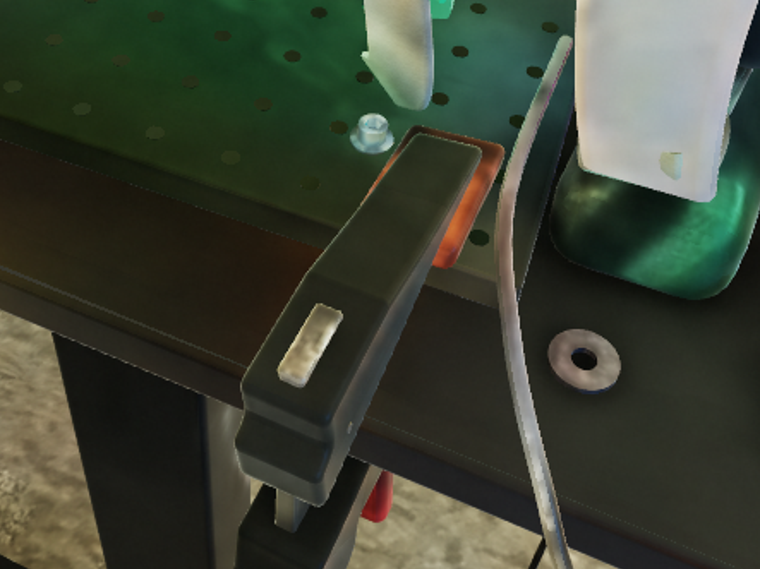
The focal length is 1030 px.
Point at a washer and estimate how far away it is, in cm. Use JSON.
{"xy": [592, 386], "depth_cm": 26.8}
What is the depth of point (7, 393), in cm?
110.0
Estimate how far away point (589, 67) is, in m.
0.216
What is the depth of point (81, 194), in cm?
31.5
